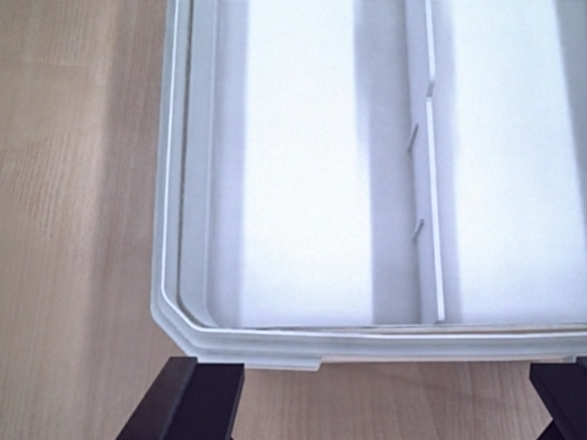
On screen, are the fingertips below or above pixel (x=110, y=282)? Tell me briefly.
In the picture, the fingertips are below pixel (x=110, y=282).
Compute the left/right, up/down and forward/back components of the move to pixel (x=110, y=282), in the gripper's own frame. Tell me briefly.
You'd move 0.116 meters left, 0.053 meters down and 0.215 meters forward.
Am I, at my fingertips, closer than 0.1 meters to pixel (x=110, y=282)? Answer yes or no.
No.
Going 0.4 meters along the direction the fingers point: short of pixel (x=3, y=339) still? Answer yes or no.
No.
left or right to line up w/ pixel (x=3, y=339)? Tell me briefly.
Pixel (x=3, y=339) is positioned to the gripper's left.
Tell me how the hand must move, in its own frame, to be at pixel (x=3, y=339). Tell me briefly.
Shift 0.166 meters left, 0.077 meters down and 0.200 meters forward.
